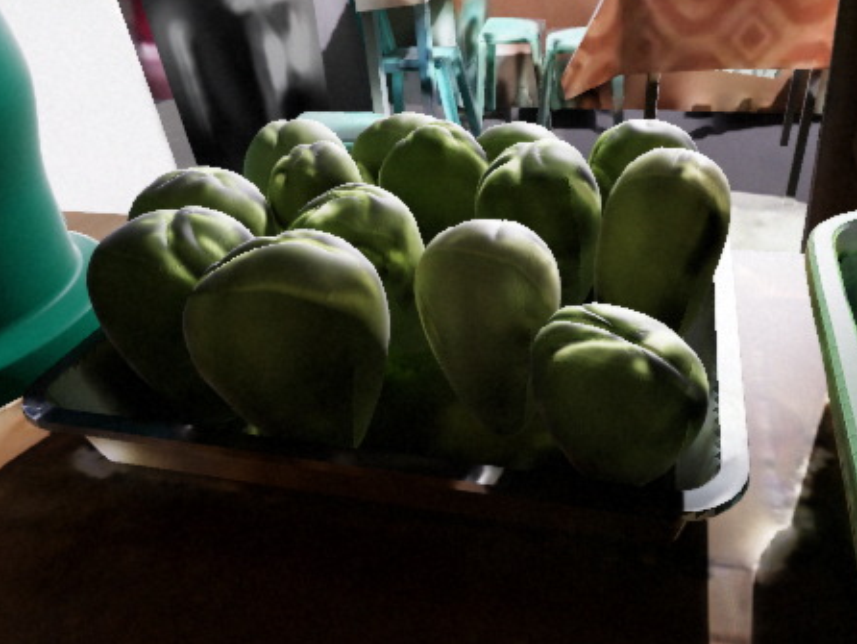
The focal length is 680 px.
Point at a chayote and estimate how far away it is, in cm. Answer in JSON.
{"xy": [623, 406], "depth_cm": 22.6}
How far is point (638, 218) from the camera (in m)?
0.316
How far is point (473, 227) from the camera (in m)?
0.289
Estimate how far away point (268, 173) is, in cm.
43.4
